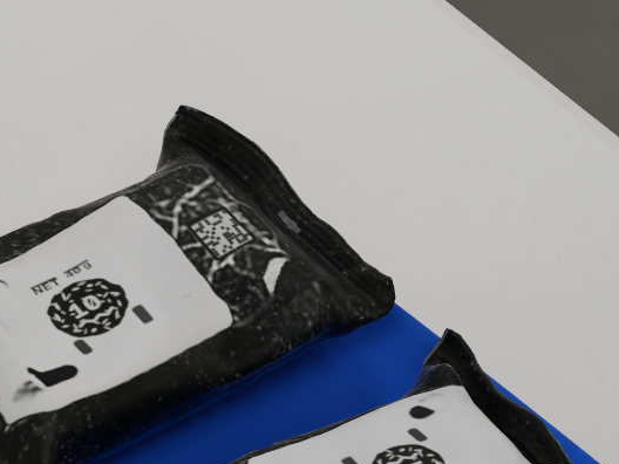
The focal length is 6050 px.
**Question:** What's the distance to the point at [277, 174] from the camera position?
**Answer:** 168 centimetres.

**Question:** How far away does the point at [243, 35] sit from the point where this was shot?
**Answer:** 188 centimetres.

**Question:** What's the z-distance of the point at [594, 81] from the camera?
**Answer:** 296 centimetres.

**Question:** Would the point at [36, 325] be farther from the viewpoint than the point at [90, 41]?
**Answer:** No.

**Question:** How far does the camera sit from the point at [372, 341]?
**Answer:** 167 centimetres.

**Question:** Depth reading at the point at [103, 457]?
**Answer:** 163 centimetres.

